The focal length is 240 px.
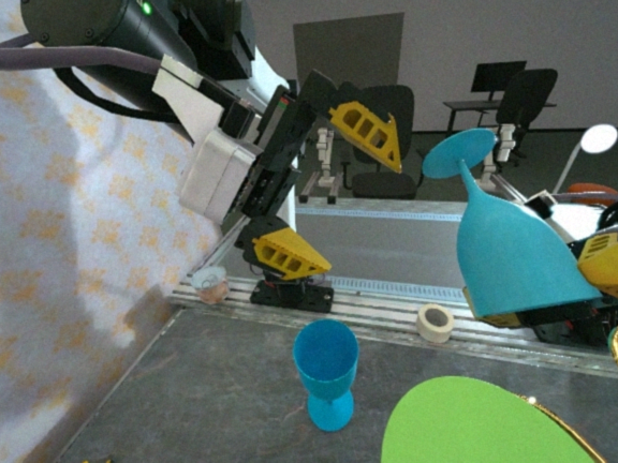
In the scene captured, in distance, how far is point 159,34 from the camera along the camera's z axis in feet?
0.458

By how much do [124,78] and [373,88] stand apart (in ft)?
6.433

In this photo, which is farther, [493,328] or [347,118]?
[493,328]

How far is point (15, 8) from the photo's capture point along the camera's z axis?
1.167 feet

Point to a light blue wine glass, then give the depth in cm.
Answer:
(504, 235), 18.2 cm

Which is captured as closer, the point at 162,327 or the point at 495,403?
the point at 495,403

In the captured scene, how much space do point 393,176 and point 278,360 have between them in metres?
1.791

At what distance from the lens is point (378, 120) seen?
15.6cm

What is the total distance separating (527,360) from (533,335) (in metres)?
0.053

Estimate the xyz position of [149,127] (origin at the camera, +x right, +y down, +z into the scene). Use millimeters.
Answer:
(-354, -236, 564)

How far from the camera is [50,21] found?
124 millimetres

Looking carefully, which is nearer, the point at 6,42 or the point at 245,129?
the point at 245,129

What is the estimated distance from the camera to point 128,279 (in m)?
0.539

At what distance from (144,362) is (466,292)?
1.905ft

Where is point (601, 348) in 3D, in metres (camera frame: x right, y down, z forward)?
(0.537, 0.214, 0.407)

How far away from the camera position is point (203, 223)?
75.9 cm

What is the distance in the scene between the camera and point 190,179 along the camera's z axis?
114 mm

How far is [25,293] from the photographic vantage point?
1.267ft
